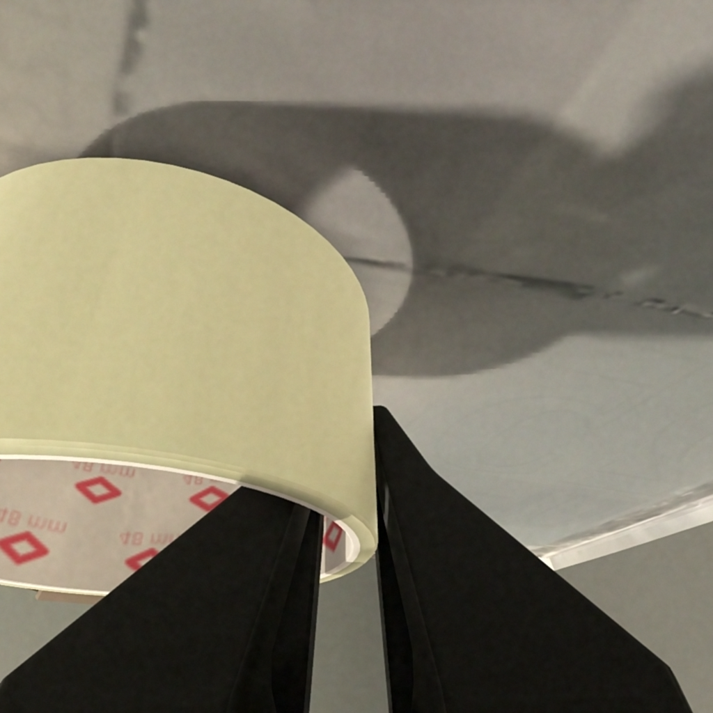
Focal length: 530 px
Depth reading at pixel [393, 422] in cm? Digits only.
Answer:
10.1
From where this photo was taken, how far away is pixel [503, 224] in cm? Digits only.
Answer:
11.3
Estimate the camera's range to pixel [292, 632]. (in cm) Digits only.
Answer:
9.0
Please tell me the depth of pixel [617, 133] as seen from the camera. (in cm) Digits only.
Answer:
9.6
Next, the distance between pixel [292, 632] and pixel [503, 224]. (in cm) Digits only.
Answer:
9.0
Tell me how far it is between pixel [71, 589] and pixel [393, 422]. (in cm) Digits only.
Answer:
8.0
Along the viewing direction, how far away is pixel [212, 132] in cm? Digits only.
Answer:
9.5
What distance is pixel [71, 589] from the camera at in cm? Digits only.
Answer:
11.4
